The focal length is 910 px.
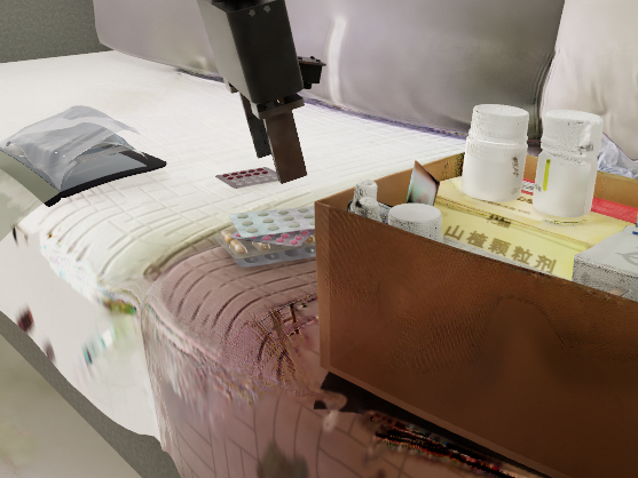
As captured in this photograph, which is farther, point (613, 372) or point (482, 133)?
point (482, 133)

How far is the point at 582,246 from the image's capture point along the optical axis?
1.757 ft

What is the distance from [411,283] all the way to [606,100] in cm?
49.0

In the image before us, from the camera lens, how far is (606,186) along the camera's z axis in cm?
63.0

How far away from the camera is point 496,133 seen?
579 millimetres

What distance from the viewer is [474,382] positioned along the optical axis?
49.6 cm

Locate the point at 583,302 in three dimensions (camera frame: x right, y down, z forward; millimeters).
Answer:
(126, 30, 436)

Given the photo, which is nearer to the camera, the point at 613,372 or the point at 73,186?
the point at 613,372

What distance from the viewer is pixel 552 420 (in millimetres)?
468

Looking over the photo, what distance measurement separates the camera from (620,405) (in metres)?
0.44

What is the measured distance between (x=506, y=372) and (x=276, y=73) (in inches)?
12.12

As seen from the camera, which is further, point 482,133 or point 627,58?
point 627,58

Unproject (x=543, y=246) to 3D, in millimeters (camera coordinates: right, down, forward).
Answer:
(136, 4, 553)

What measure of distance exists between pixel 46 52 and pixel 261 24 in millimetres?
1127

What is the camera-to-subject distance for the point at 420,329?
1.678 feet

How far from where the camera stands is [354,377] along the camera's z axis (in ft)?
1.85

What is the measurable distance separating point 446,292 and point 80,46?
1.38 meters
